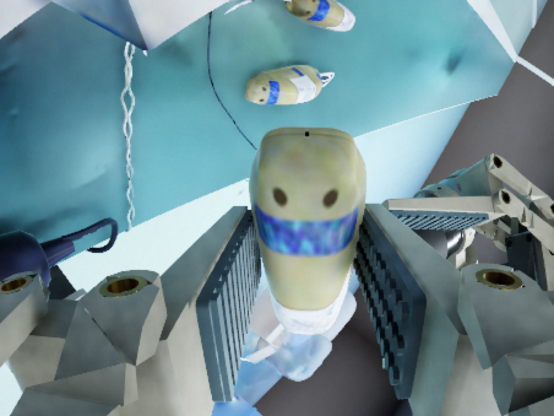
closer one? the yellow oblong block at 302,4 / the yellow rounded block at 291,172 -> The yellow rounded block
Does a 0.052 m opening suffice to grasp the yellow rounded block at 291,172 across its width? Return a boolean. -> True
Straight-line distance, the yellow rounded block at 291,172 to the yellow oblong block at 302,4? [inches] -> 9.8 in
